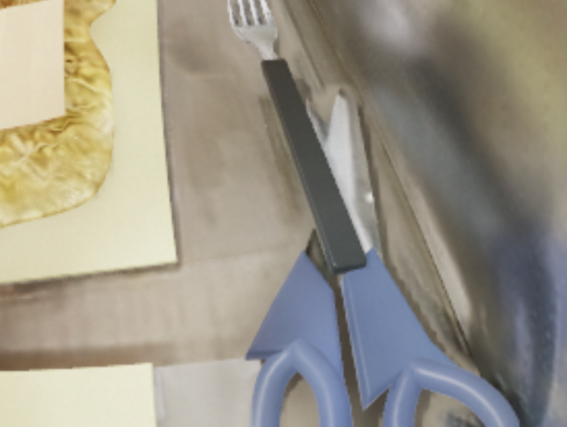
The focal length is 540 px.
Which one is less deep in the scene, the surface at column 505, row 187 or the surface at column 150, row 245?

The surface at column 505, row 187 is closer.

Is it more than 11cm from the camera to the blue handled scissors at column 402, row 365?

Yes

Depth estimate for the surface at column 414, row 189, please.

19.8cm.

please estimate depth for the surface at column 69, row 152

Roughly 19.6cm from the viewpoint.

What's the z-distance of the surface at column 369, row 235 from the camera?

Estimated at 19.2cm.

How long would a straight line from the blue handled scissors at column 402, row 365 to the surface at column 414, row 189 be?

Roughly 7.1cm in a straight line.

What depth would a depth sensor at the camera report for the surface at column 267, row 419?

I'd say 15.0cm.

Would you say the surface at column 249, row 355 lies more than 40cm from where the camera is?

No

